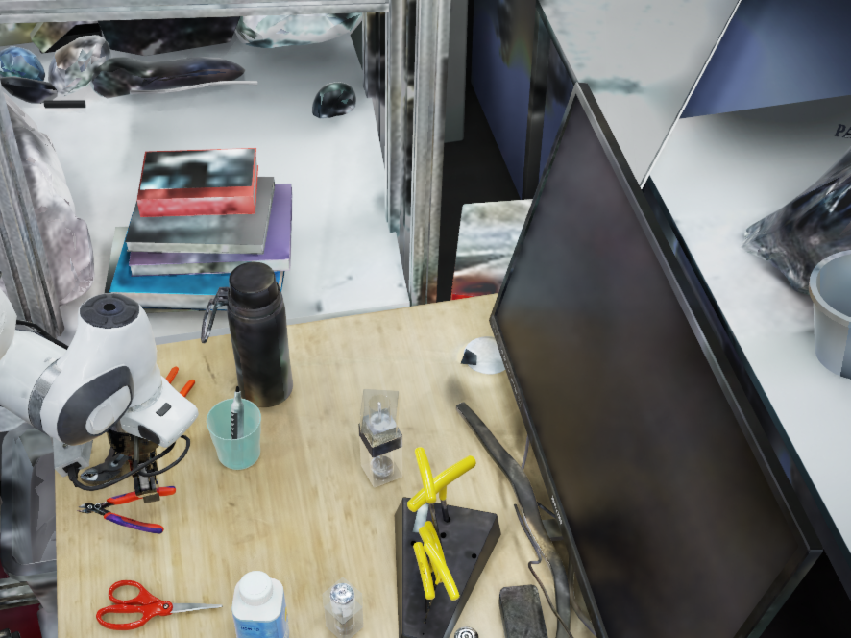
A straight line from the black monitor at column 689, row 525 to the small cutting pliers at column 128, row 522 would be 0.74m long.
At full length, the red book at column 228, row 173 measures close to 0.19m.
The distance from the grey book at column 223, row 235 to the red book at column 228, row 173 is 0.12m.
